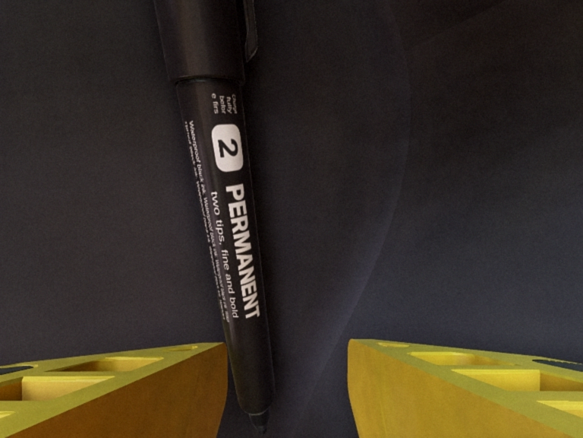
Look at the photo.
distance the black marker pen at (184, 29) to point (127, 106): 23 millimeters
closest to lens, point (392, 184) or the black marker pen at (184, 29): The black marker pen at (184, 29)
camera range to point (119, 200): 57 millimeters
point (408, 366) depth (from camera): 33 millimeters
lens-to-point (29, 106) distance: 48 millimeters
camera depth of point (50, 256): 57 millimeters
range to point (442, 303): 61 millimeters
distance point (50, 256) to point (408, 366): 79 millimeters
